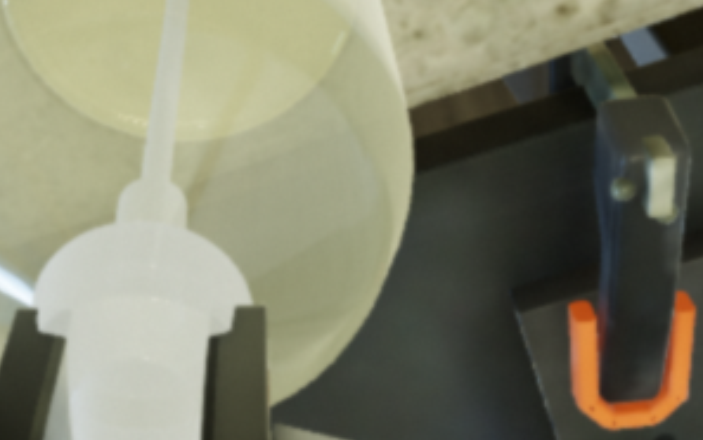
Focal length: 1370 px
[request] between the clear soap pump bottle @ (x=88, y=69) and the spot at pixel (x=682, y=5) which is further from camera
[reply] The spot at pixel (x=682, y=5), it's more distant.
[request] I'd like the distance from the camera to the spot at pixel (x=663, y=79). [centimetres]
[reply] Depth: 39.2 centimetres.
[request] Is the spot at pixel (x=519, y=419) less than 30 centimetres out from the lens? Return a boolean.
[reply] False
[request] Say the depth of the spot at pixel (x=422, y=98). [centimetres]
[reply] That's 38.1 centimetres.
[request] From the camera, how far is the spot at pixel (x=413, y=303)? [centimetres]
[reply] Roughly 41.2 centimetres from the viewpoint.
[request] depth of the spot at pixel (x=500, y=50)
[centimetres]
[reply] The spot at pixel (x=500, y=50) sits about 37.6 centimetres away.
